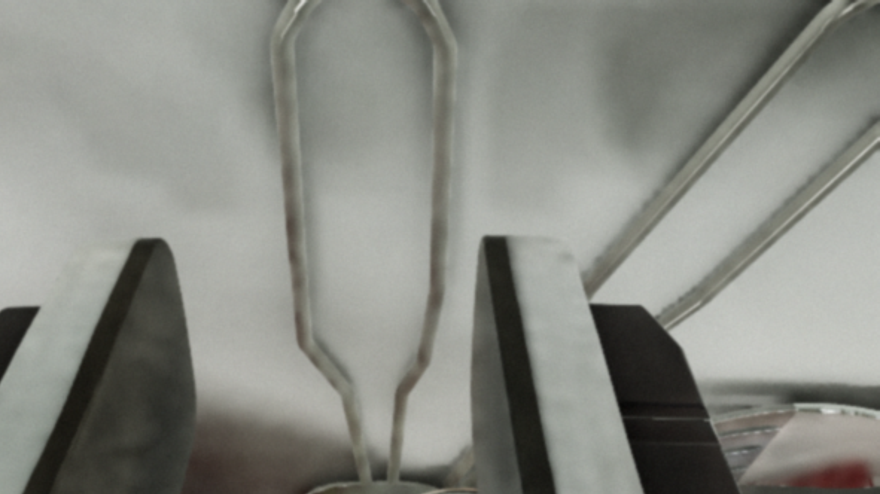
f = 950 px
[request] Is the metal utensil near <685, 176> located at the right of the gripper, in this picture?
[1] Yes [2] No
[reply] [1] Yes
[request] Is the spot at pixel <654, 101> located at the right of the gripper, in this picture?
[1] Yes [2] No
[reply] [1] Yes
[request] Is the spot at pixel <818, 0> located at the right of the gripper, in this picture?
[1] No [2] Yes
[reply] [2] Yes
